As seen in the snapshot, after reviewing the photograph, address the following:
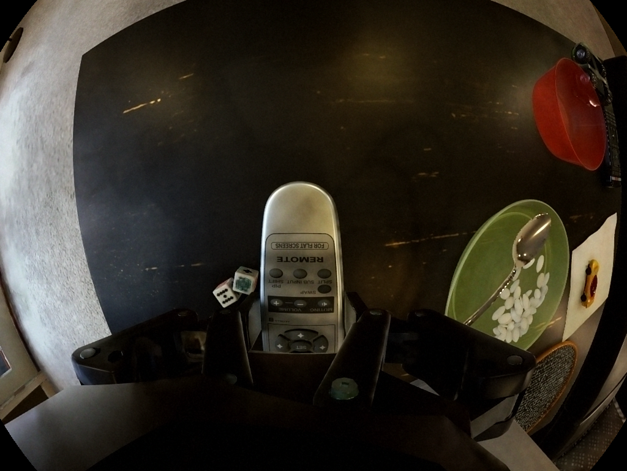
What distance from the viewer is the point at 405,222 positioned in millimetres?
191

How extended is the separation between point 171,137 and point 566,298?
505mm

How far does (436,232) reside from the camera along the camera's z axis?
0.632 ft

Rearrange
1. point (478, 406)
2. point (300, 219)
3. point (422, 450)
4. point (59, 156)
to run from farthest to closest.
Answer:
point (59, 156), point (300, 219), point (478, 406), point (422, 450)

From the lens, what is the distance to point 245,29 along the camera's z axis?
158 mm

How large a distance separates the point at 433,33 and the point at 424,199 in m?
0.159

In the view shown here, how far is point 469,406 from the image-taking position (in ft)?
0.144

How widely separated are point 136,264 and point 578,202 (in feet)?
1.674

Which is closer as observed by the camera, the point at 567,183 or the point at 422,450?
the point at 422,450

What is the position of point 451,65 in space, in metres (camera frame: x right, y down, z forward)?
(0.124, -0.153, 0.164)

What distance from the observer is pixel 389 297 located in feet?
0.666

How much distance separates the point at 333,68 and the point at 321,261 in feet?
0.499

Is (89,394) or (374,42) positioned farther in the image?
(374,42)

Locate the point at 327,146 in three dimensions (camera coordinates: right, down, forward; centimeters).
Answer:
(1.1, -6.6, 17.9)

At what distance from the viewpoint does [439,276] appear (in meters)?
0.200

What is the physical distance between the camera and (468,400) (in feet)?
0.153

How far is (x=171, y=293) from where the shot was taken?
201 millimetres
